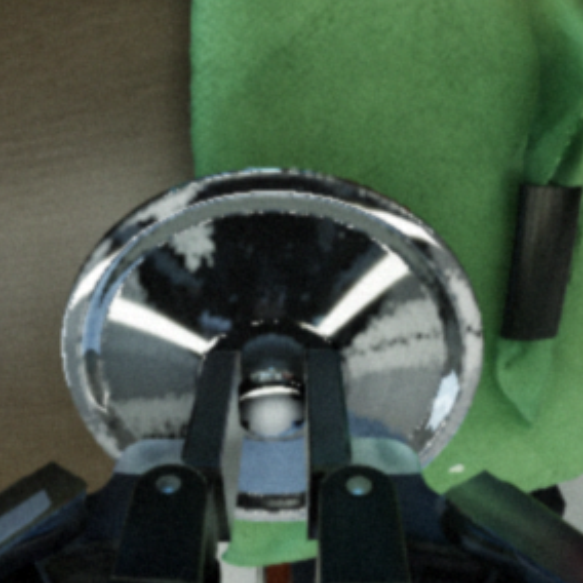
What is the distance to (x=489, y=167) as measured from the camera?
0.483 feet

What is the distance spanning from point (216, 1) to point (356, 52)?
0.121ft

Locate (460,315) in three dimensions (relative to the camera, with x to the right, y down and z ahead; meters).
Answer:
(0.037, 0.006, 0.124)

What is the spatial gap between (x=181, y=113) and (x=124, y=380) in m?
0.070

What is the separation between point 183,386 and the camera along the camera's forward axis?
0.131m

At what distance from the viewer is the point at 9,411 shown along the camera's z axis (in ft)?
0.636

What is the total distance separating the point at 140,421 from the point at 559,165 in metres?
0.127

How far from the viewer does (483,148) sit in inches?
5.69

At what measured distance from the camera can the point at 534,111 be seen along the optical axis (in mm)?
140

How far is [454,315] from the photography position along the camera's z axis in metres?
0.125

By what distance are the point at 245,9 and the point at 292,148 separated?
0.037 metres

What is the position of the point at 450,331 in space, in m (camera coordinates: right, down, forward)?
(0.036, 0.009, 0.128)

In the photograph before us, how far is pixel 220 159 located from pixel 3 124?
6.6cm

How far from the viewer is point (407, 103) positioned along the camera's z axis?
139 millimetres

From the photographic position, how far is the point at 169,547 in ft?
0.242

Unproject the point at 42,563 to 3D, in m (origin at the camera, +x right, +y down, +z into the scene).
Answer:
(-0.039, 0.044, 0.079)

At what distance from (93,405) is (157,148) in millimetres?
69

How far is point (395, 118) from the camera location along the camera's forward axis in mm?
141
